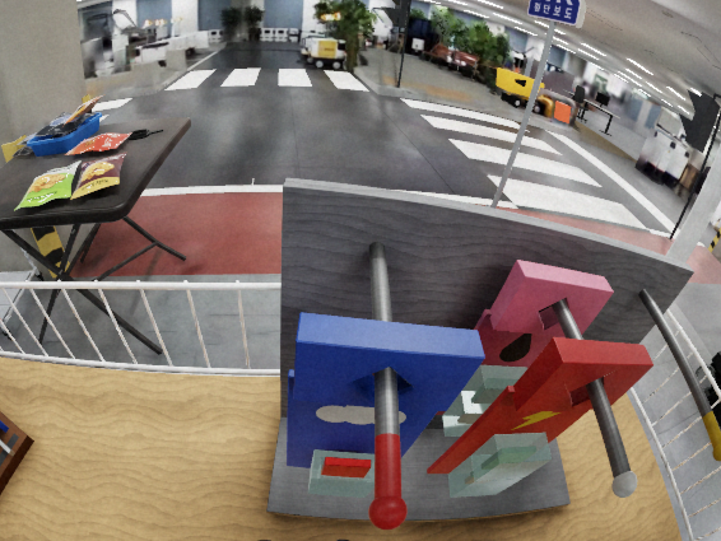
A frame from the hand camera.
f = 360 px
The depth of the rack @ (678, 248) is 214 mm.
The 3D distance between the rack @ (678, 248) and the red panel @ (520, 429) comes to 243 mm.
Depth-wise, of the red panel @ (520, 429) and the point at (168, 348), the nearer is the red panel @ (520, 429).
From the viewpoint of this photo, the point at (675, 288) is 124 mm away.
